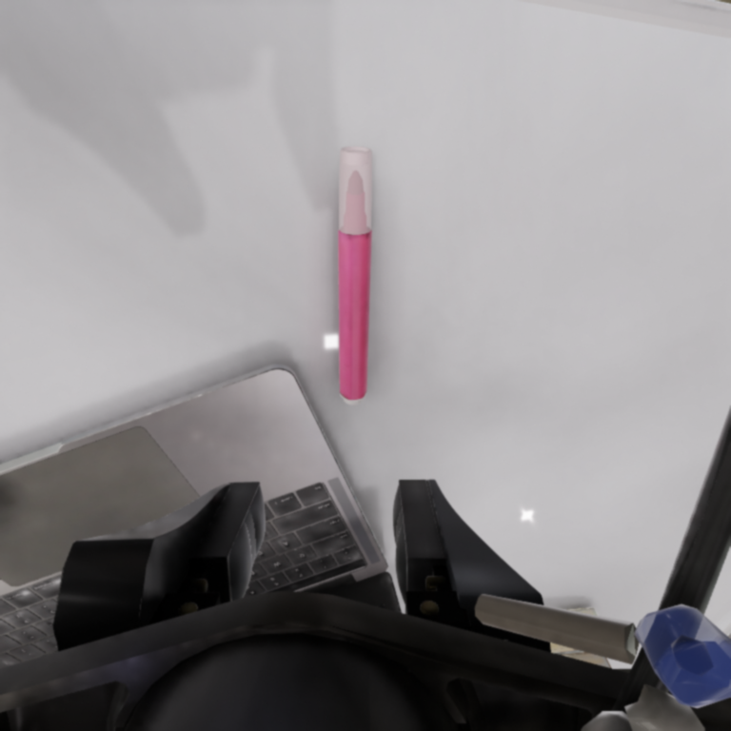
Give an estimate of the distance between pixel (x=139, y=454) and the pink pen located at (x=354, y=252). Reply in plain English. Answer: Roughly 157 mm.
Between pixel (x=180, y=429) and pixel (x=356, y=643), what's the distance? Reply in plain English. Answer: My estimate is 203 mm.
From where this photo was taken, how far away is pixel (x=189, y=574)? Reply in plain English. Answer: About 121 mm.
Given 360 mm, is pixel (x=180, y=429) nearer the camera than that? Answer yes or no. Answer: Yes.
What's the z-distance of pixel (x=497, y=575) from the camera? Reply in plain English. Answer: I'd estimate 113 mm.
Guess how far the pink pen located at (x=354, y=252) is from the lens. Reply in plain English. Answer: Approximately 213 mm.
